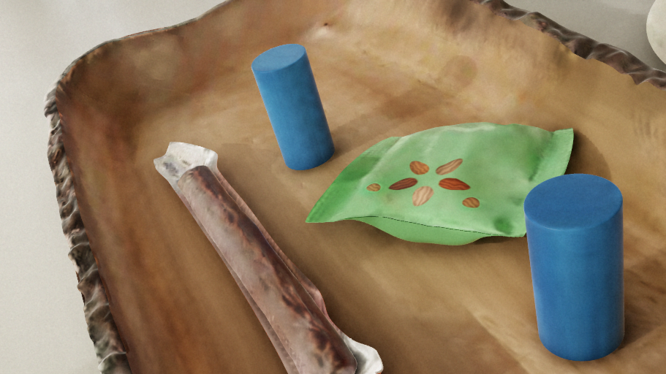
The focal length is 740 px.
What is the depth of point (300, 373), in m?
0.276
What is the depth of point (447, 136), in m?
0.349
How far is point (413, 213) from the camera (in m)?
0.315
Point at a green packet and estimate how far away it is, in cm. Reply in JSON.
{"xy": [410, 172], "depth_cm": 33.5}
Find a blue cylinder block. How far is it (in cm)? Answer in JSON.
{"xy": [309, 138], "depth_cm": 39.3}
